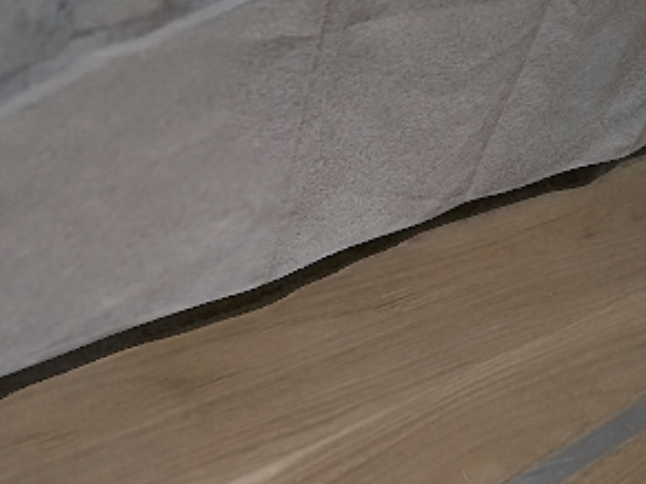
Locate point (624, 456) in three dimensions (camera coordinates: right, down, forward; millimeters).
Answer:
(230, 164, 619)

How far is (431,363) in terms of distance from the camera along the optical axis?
64.5cm

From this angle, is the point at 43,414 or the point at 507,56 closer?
the point at 43,414

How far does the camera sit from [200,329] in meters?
0.61

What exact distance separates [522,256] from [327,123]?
0.34 meters

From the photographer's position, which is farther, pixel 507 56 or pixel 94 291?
pixel 507 56

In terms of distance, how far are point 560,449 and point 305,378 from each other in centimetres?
19.9

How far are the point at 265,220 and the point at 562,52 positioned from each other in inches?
11.13

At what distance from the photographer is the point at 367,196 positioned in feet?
1.99

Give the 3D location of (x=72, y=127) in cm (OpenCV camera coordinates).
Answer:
(-12.7, -5.8, 40.0)

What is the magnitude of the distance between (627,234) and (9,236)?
654mm

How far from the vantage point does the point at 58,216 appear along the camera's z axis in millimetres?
428

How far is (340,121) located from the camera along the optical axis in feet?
1.73

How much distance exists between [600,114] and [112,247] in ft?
1.63

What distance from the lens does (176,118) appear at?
0.44 metres

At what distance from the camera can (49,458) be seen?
496mm

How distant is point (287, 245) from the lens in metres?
0.57

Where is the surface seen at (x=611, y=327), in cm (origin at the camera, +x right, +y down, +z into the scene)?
(25.8, 7.7, 73.4)

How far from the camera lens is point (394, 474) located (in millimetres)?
553

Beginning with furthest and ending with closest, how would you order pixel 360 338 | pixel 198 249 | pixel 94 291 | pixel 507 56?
pixel 360 338 → pixel 507 56 → pixel 198 249 → pixel 94 291

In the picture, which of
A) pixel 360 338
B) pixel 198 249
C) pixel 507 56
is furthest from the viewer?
pixel 360 338

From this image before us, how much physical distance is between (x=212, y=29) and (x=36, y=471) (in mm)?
290
